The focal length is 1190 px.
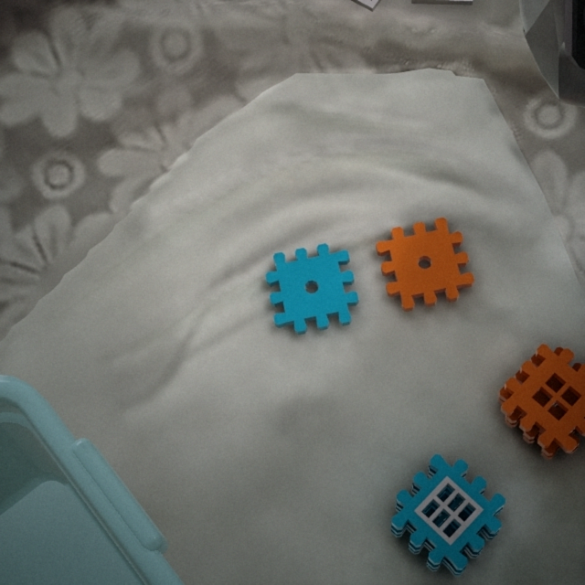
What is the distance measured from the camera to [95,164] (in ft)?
2.311

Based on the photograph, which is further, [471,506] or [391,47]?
[391,47]

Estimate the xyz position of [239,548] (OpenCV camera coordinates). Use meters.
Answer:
(-0.028, 0.134, 0.624)

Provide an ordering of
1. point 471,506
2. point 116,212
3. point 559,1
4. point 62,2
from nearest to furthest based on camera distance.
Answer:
point 559,1 < point 471,506 < point 116,212 < point 62,2

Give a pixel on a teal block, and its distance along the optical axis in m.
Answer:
[303,271], 0.666 m

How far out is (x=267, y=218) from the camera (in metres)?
0.685

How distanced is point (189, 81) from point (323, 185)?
0.107 metres

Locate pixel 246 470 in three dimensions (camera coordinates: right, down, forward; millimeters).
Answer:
(-25, 95, 638)

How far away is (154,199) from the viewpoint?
2.276 ft

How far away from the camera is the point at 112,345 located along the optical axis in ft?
2.185

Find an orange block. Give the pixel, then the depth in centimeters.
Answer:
(531,406), 61.9 centimeters

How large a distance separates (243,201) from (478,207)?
0.134 m

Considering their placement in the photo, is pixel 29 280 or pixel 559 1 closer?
pixel 559 1

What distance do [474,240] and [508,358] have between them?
0.071 m

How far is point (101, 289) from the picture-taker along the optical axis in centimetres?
67.8

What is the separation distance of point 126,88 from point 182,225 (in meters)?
0.098

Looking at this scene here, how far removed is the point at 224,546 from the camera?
625 millimetres

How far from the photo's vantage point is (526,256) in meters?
0.667

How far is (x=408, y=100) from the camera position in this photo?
70.4cm
